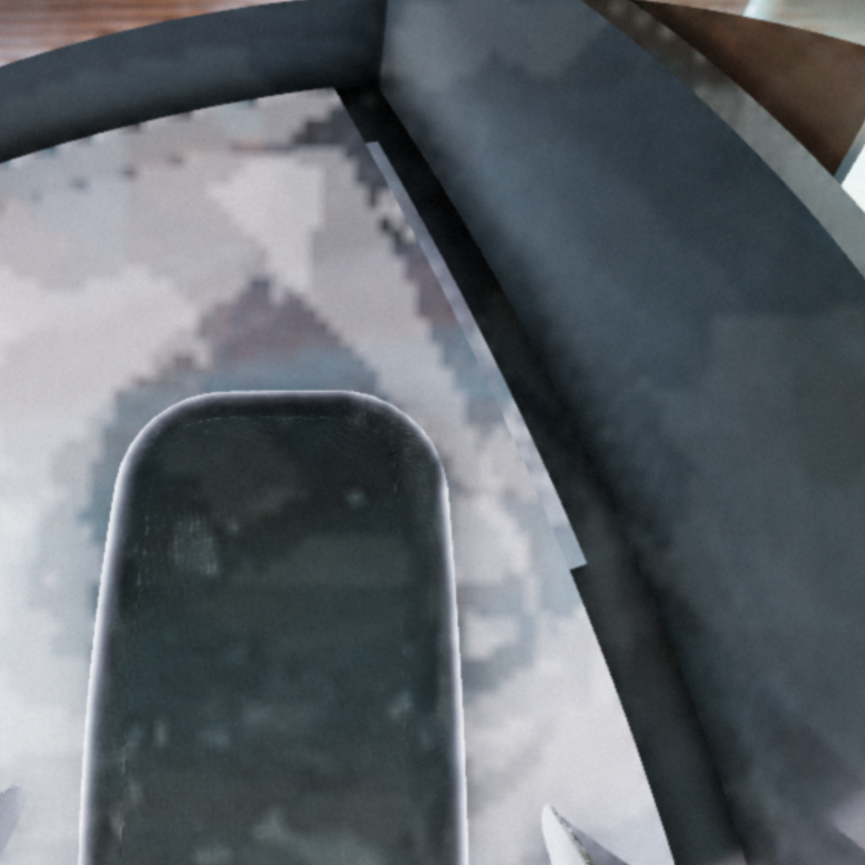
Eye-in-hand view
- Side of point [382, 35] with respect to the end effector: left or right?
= right
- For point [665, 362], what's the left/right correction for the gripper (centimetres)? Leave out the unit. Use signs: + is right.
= +7.9
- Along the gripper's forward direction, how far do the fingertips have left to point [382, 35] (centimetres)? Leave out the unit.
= 15.9
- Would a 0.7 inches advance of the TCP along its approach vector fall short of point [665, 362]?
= yes
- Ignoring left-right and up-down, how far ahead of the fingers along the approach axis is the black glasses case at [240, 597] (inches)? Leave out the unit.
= 0.3
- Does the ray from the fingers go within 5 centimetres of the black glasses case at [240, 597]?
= yes
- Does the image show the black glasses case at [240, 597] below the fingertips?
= no
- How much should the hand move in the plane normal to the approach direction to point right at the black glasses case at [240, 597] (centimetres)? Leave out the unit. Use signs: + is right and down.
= -0.5, -3.5
